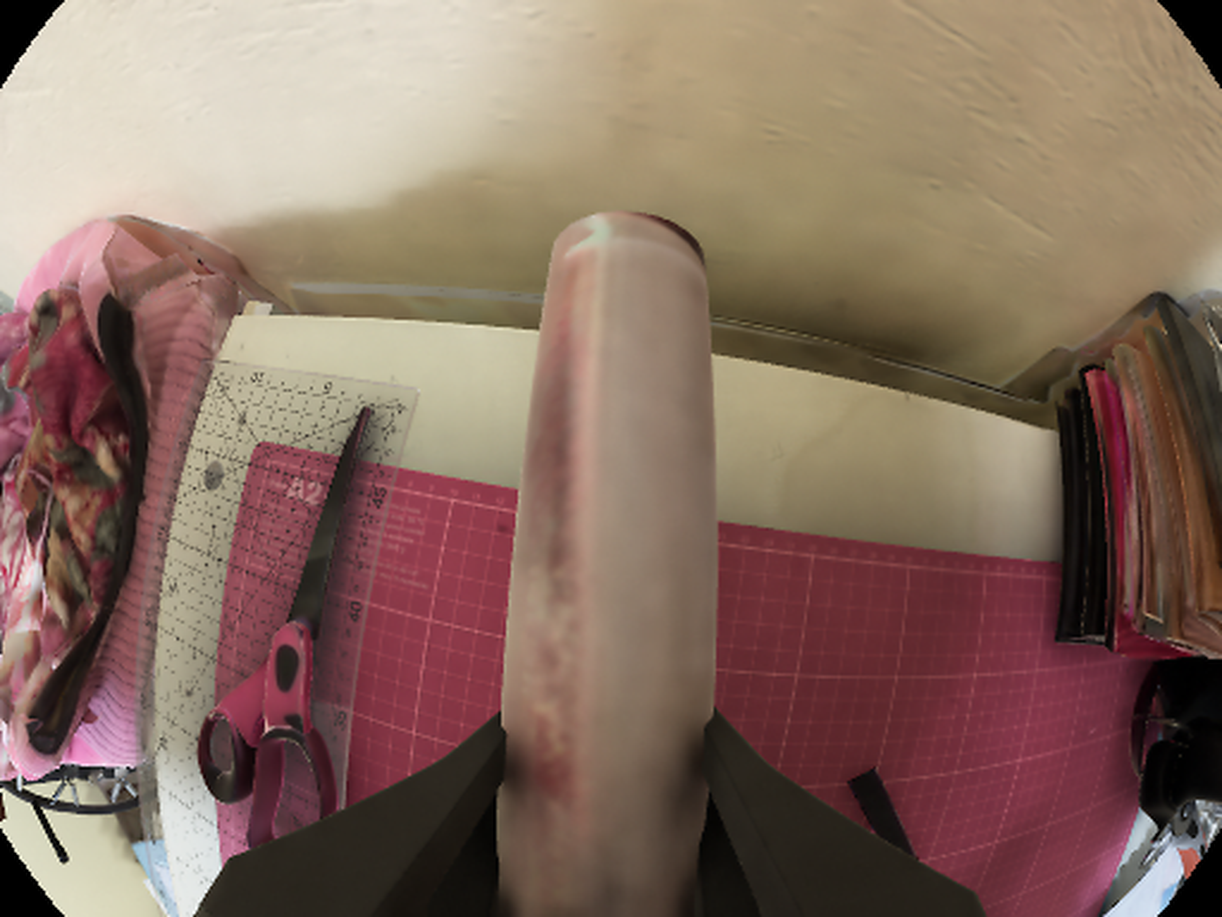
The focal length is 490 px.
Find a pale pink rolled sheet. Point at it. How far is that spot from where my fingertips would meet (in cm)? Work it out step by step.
Where the fingertips would meet: pixel (608, 719), depth ≈ 10.0 cm
Pale pink rolled sheet: pixel (581, 648), depth ≈ 7.8 cm
Forward = object depth - fingertip depth = 7.8 - 10.0 = -2.2 cm
Right of the fingertips ≈ -0.4 cm
Down from the fingertips ≈ -2.7 cm
Straight-line distance = √(forward² + right² + down²) = √((-2.2)² + (-0.4)² + (-2.7)²) = 3.5 cm
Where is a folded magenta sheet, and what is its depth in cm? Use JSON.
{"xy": [1115, 512], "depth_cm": 14.5}
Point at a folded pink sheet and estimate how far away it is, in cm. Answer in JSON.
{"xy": [1142, 624], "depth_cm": 11.5}
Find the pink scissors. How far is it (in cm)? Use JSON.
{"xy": [273, 681], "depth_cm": 15.6}
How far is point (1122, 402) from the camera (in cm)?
15.5
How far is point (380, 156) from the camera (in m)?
0.17
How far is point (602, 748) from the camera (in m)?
0.07
